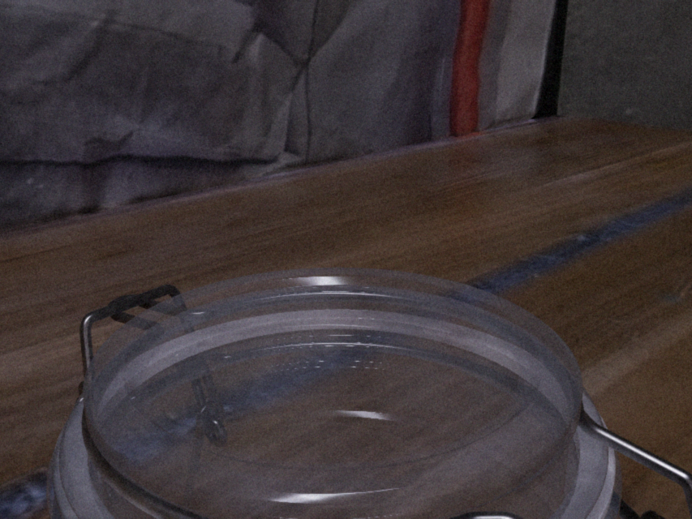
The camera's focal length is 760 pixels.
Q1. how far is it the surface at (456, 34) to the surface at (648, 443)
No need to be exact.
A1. 22in

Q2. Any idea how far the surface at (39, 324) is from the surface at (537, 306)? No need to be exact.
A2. 9in

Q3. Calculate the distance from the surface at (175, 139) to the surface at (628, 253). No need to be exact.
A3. 12in

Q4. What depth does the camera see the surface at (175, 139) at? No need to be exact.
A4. 21in

